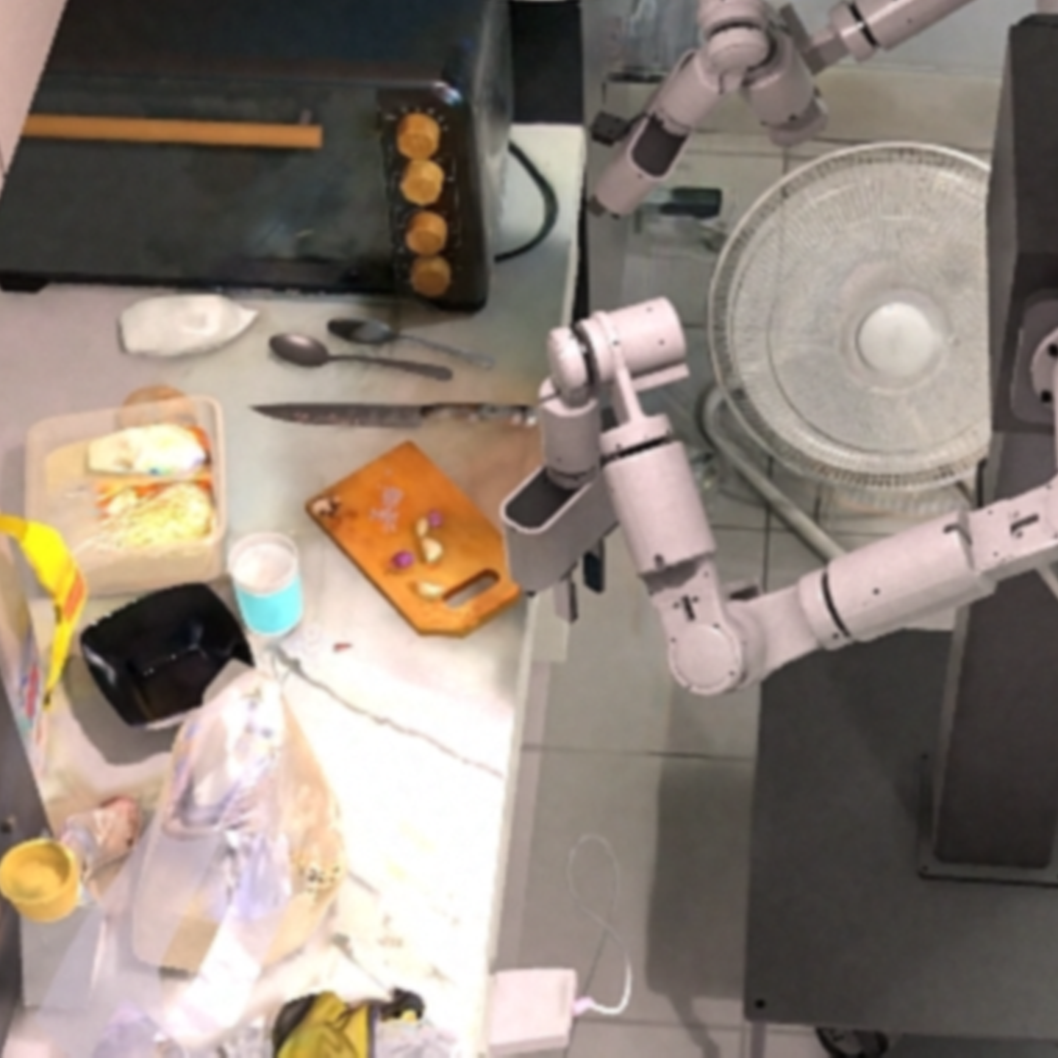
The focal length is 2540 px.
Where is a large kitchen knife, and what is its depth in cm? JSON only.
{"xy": [498, 415], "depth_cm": 265.3}
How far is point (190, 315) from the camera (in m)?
2.725
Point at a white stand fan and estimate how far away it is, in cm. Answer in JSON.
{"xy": [842, 306], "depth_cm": 341.3}
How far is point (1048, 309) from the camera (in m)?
2.149
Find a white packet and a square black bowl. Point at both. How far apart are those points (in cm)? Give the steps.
White packet: at (148, 334), depth ~ 271.7 cm
Square black bowl: at (159, 642), depth ~ 244.9 cm
Difference in the image plane ~ 30.9 cm
Depth difference = 271.7 - 244.9 = 26.8 cm
Straight-line distance = sqrt(difference in the image plane**2 + depth difference**2) = sqrt(30.9**2 + 26.8**2) = 40.9 cm
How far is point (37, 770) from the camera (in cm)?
235.5
